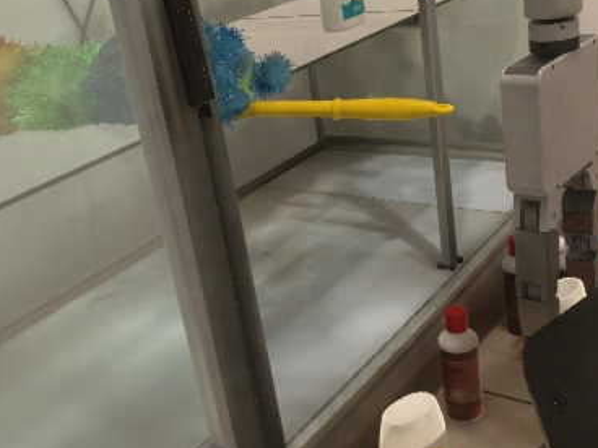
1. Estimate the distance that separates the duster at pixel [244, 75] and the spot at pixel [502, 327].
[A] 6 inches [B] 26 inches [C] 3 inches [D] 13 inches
B
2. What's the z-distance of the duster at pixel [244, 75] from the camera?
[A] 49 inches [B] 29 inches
B
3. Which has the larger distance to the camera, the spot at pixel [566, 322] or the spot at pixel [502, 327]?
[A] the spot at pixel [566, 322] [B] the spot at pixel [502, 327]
B
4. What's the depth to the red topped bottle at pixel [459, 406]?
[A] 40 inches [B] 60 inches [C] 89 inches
A
